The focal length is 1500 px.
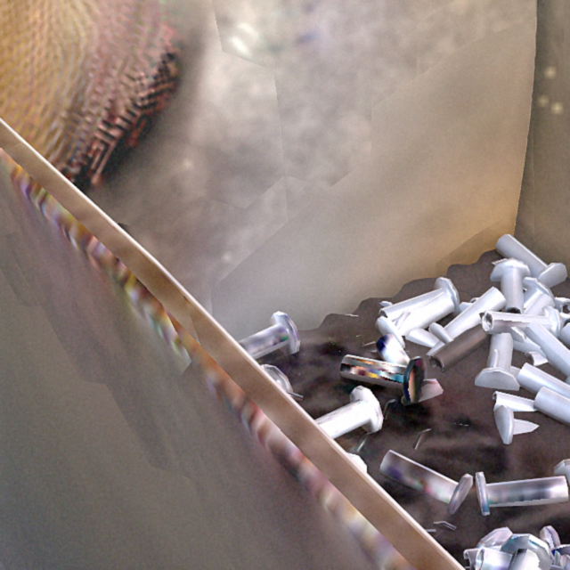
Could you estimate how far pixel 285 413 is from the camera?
166 mm

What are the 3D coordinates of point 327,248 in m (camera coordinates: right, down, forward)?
(0.012, -0.010, 0.424)

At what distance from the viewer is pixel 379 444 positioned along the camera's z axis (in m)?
0.384

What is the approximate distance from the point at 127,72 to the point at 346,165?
0.224 ft

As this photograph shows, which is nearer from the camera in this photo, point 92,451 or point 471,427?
point 92,451

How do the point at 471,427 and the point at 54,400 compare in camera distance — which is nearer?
the point at 54,400

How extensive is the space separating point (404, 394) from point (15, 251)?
17.2 cm

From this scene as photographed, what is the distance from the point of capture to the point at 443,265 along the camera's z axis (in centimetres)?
44.9

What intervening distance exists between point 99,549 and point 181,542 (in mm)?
58

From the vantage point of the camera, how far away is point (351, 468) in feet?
0.519

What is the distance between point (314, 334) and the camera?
421mm

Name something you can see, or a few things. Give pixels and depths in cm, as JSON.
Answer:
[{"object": "rivet", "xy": [416, 369], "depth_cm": 38.9}]

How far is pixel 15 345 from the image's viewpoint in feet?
0.874

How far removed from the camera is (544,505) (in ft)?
1.199

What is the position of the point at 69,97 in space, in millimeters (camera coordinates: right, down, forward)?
(-53, -46, 370)

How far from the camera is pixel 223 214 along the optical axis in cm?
40.4

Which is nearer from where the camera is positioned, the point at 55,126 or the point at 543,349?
the point at 55,126

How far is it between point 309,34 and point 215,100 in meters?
0.030
